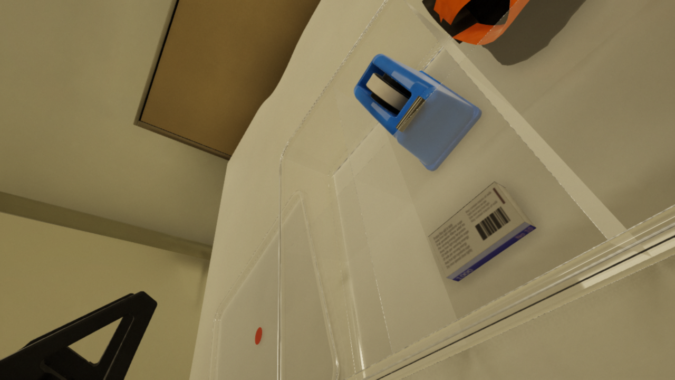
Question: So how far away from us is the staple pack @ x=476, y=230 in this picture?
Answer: Approximately 7.1in

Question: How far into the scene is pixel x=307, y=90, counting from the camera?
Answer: Approximately 22.3in

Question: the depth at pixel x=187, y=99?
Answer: Approximately 33.9in

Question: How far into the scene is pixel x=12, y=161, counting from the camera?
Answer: Approximately 42.7in

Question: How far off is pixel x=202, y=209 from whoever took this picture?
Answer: Approximately 53.3in

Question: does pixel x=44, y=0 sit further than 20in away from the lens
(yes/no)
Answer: Yes

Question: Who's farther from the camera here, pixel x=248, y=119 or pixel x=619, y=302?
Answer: Pixel x=248, y=119

